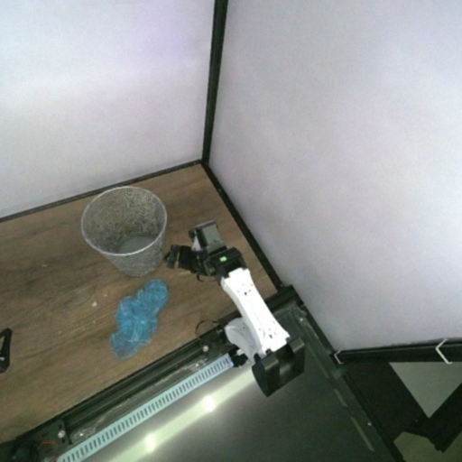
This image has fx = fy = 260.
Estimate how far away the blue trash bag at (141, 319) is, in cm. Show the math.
Physical size ≈ 13.8 cm
Edges: (116, 310), (157, 325)
Size in the image = √((157 - 116)² + (325 - 310)²) = 44 px
Depth = focal length · physical size / size in the image = 260 · 13.8 / 44 = 81.5 cm
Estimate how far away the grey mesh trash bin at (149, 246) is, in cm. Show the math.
Physical size ≈ 23.5 cm
Edges: (104, 257), (156, 195)
Size in the image = √((156 - 104)² + (257 - 195)²) = 81 px
Depth = focal length · physical size / size in the image = 260 · 23.5 / 81 = 75.4 cm
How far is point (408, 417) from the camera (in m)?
0.855
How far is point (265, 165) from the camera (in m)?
0.872
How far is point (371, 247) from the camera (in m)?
0.611
